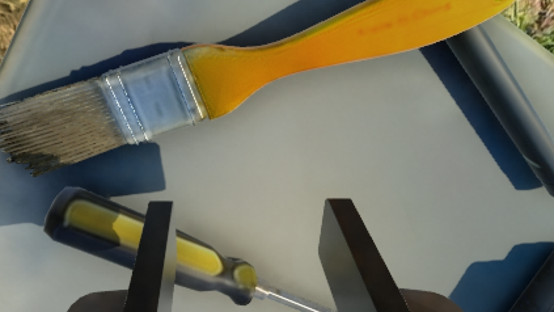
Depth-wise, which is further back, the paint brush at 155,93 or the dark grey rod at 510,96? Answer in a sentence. Of the paint brush at 155,93 and the dark grey rod at 510,96, the one sitting further away is the dark grey rod.
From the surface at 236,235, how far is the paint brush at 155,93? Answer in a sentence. A straight line from the surface at 236,235 to the paint brush at 155,93 would be 7.5 cm long.
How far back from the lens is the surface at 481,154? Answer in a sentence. In camera coordinates, the surface at 481,154 has a depth of 18.3 cm.
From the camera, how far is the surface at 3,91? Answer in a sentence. The surface at 3,91 lies at roughly 12.2 cm from the camera.
